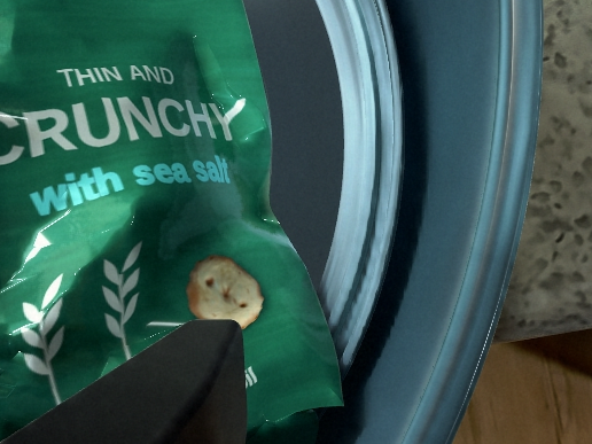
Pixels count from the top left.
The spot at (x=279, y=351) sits 11 centimeters from the gripper's fingertips.
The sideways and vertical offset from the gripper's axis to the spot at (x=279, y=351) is 3 centimeters to the left and 5 centimeters down.
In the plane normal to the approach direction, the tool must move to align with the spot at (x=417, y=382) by 0 centimeters to the left and 4 centimeters down.
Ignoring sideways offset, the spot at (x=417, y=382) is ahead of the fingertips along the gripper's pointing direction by 7 centimeters.
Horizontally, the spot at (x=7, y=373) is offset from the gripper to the left.
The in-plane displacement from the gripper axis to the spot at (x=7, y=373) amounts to 7 centimeters to the left and 4 centimeters down.
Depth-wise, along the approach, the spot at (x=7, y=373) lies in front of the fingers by 7 centimeters.
